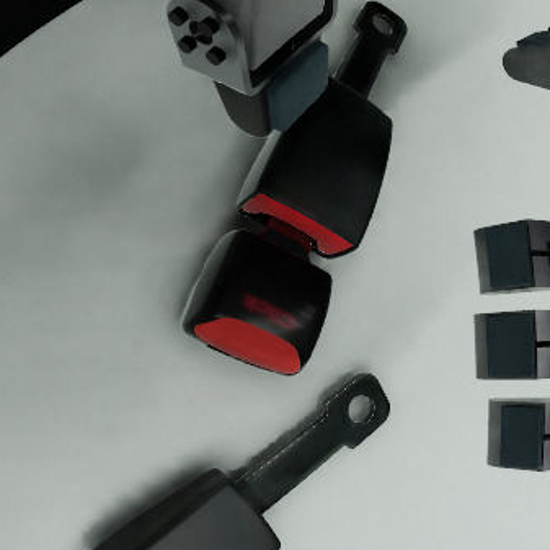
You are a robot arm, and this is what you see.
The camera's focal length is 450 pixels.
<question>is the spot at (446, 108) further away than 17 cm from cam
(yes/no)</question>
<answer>Yes.</answer>
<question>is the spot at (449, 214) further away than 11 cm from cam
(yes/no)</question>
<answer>Yes.</answer>
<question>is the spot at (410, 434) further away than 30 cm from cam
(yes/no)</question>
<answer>No.</answer>
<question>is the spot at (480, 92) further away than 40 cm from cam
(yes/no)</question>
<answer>No.</answer>
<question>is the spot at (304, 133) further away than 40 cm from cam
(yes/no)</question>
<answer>No.</answer>
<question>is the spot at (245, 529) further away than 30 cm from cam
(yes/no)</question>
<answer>No.</answer>
